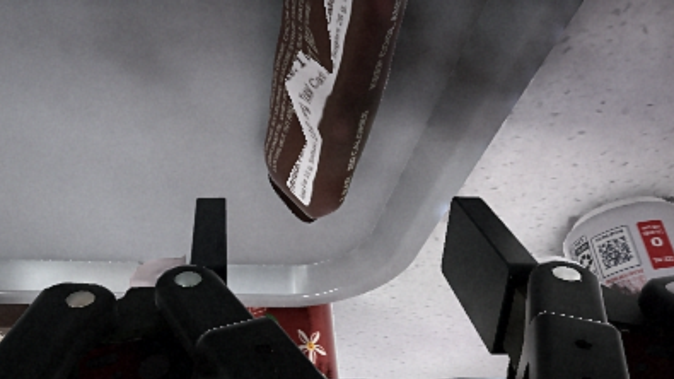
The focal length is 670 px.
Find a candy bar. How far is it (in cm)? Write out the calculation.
Location: (314, 169)
Opposite edges: (271, 90), (375, 116)
Apparent size = √((375 - 271)² + (116 - 90)²) = 107 px
Actual size ≈ 3.6 cm
Depth = focal length · actual size / apparent size = 670 · 3.6 / 107 = 22.5 cm
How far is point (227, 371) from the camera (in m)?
0.092
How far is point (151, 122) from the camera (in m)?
0.253
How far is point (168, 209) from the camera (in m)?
0.304
